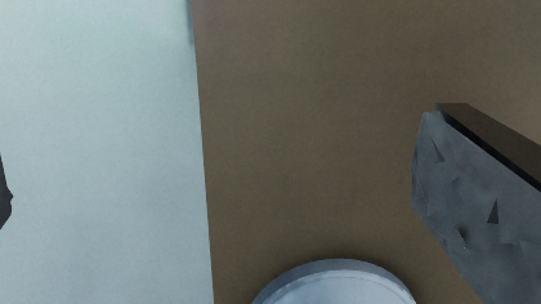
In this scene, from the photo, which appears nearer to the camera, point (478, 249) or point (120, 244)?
point (478, 249)

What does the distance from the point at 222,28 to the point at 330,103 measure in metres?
0.031

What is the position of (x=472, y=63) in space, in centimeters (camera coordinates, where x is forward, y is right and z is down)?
(11.6, 4.6, -2.0)

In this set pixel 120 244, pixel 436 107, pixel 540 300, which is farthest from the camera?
pixel 120 244

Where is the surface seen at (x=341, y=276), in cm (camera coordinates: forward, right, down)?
(12.9, 1.8, 3.2)

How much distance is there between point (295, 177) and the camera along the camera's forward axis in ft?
0.404

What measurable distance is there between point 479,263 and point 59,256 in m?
0.107

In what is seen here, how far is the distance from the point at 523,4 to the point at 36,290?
14.0 centimetres

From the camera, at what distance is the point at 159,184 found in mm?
121

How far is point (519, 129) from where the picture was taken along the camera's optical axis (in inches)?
4.91

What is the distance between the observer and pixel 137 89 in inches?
4.33

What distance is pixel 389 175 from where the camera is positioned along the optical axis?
12.6cm

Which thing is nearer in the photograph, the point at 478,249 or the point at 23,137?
the point at 478,249

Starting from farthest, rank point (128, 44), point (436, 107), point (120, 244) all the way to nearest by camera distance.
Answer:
point (120, 244) → point (128, 44) → point (436, 107)

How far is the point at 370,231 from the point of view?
0.132 metres

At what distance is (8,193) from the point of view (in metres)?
0.066

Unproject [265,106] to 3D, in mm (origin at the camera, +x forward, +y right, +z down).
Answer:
(115, -1, -11)

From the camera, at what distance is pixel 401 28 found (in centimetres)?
11.1

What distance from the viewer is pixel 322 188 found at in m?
0.126

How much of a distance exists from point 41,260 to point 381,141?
0.094m

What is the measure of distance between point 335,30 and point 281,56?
0.013 metres

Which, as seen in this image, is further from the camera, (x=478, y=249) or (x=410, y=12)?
(x=410, y=12)
